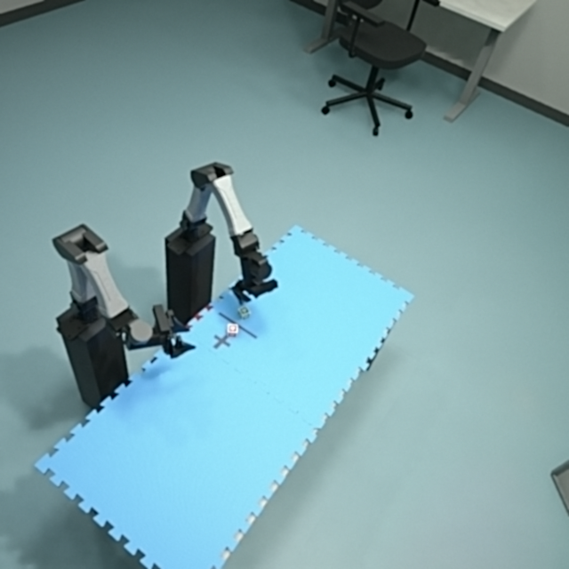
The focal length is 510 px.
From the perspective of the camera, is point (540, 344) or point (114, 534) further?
point (540, 344)

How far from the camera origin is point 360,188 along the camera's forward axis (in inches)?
126.67

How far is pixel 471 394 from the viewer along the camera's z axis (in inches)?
93.59

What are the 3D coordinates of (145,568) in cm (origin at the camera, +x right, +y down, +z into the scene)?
(-47.8, 97.6, 174.8)

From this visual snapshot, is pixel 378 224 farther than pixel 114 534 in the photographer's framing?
Yes

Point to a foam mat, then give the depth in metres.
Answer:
[221,402], 1.635 metres

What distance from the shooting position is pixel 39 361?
217.2 cm

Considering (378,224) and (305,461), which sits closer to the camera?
(305,461)

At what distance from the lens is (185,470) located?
1.48 meters

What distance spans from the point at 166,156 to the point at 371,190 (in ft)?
4.25

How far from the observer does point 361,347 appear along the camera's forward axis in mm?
1859

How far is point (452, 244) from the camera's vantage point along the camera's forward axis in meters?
3.01

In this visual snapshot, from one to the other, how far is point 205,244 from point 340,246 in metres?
1.10

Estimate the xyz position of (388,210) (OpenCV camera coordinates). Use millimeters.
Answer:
(642, -456, 3126)

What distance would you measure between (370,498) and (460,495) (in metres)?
0.38

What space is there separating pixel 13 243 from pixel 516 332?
261.4 cm

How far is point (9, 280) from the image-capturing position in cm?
240.8

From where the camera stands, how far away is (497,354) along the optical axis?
2547 millimetres
